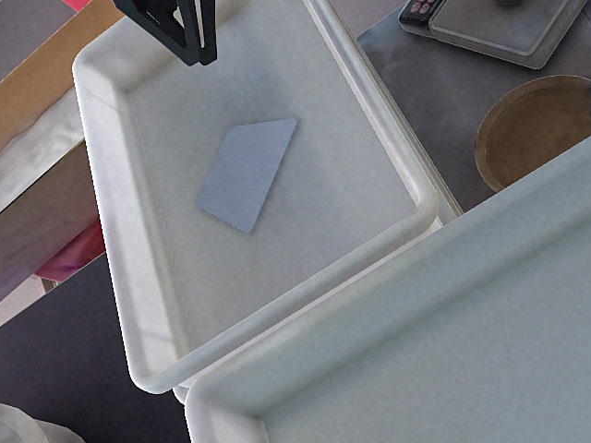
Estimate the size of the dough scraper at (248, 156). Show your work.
True span ≈ 11.5 cm
Edge pixels: (222, 220), (263, 122)
Apparent span = √((263 - 222)² + (220 - 122)²) = 106 px
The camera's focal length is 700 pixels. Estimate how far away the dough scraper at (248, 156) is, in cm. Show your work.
Depth = focal length · true span / apparent span = 700 · 11.5 / 106 = 75.9 cm
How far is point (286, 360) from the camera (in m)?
0.549
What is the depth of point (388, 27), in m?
0.970
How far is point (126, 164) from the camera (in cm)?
78.0
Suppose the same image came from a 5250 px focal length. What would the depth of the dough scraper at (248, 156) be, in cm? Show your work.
Depth = focal length · true span / apparent span = 5250 · 11.5 / 106 = 569.6 cm
